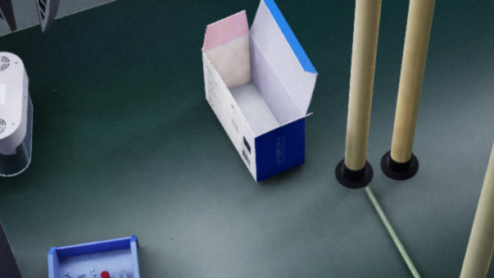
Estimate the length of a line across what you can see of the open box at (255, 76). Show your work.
Actual size ≈ 21.9 cm
Opposite edges: (222, 19), (304, 158)
Size in pixels = √((304 − 222)² + (158 − 19)²) = 161 px
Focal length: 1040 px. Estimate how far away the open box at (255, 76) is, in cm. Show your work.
Depth = focal length × actual size ÷ size in pixels = 1040 × 21.9 ÷ 161 = 141.5 cm
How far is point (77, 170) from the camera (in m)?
1.46
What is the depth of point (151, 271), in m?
1.36
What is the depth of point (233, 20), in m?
1.42
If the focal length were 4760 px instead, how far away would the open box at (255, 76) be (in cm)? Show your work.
Depth = focal length × actual size ÷ size in pixels = 4760 × 21.9 ÷ 161 = 647.5 cm
